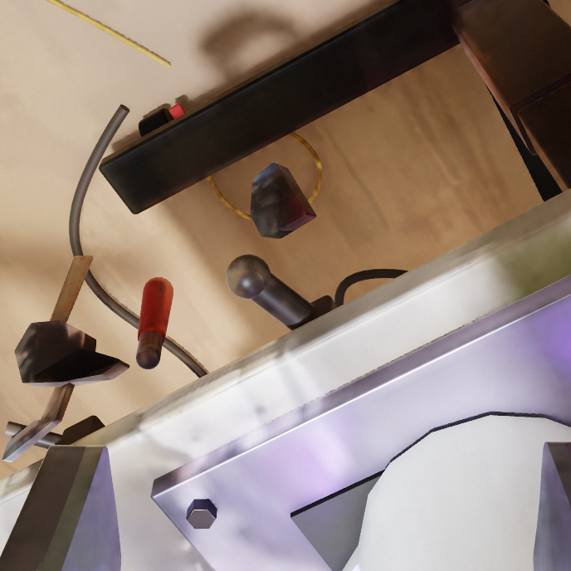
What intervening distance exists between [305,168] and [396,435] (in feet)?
2.733

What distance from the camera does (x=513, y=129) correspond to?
1.176m

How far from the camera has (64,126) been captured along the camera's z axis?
1279mm

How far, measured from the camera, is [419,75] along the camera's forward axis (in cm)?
124.8

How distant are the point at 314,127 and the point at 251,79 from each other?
135 mm

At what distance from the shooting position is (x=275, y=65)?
1.171 metres

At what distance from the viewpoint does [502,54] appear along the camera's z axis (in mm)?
927

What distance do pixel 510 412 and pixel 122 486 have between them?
21.2cm

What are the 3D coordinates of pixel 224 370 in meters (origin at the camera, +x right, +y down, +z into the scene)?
(-0.032, 0.045, 0.528)

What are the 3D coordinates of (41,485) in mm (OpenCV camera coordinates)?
(-29, 24, 121)

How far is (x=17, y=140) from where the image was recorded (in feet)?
4.225

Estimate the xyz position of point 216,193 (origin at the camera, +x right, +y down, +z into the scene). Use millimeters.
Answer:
(-90, -119, 1314)

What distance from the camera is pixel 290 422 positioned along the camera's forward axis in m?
0.508

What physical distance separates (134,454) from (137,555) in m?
0.072

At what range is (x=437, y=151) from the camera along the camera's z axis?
1.296 m

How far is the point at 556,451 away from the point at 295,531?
1.404ft

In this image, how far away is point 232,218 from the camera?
1340 mm

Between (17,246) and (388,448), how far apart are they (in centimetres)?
95.2
